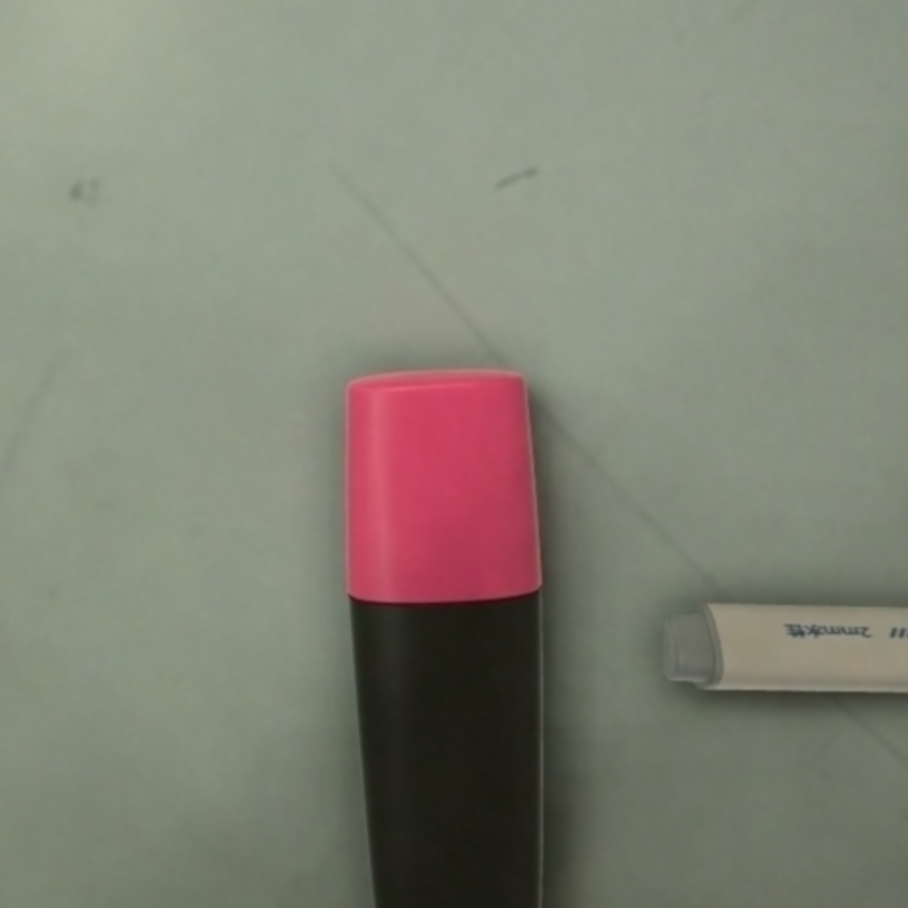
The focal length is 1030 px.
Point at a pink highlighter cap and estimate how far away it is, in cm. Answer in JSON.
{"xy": [403, 451], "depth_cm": 14.1}
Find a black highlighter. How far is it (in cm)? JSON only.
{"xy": [436, 890], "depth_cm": 15.4}
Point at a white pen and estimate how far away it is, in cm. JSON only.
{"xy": [851, 654], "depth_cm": 15.0}
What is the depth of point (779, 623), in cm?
15.3
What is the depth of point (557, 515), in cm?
15.9
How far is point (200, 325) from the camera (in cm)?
15.5
